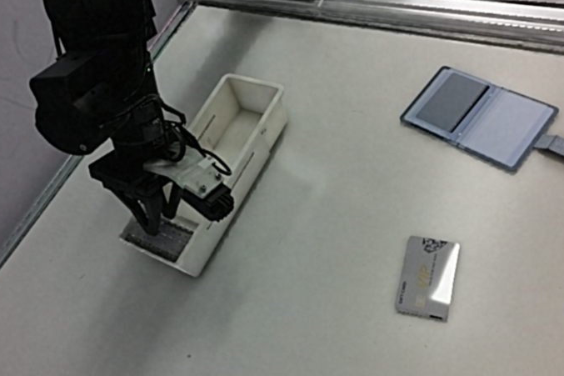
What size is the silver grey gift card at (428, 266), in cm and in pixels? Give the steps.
Physical size ≈ 8.4 cm
Edge pixels: (420, 312), (433, 239)
Size in the image = √((433 − 420)² + (312 − 239)²) = 74 px
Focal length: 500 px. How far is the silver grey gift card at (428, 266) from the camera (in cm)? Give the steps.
Distance from the camera = focal length × physical size / size in the image = 500 × 8.4 / 74 = 56.8 cm
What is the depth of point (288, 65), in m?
0.760
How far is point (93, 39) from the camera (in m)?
0.460
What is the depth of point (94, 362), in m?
0.599
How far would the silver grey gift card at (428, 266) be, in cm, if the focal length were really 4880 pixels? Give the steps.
Distance from the camera = focal length × physical size / size in the image = 4880 × 8.4 / 74 = 553.9 cm
